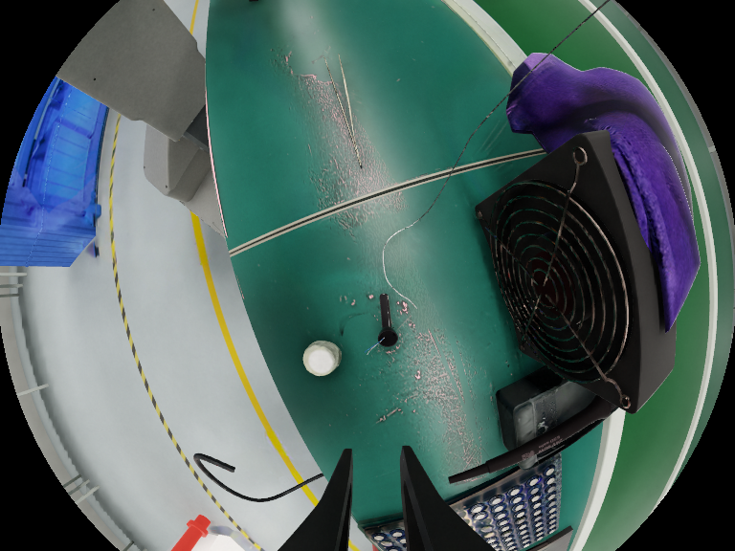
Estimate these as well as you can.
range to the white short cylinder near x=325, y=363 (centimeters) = 16.7
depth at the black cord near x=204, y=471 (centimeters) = 13.8
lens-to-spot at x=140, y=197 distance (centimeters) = 96.8
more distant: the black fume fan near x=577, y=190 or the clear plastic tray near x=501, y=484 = clear plastic tray
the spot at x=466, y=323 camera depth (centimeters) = 17.5
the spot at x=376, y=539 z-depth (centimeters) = 16.3
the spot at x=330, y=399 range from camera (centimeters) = 18.0
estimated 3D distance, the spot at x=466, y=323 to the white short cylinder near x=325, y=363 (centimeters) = 10.4
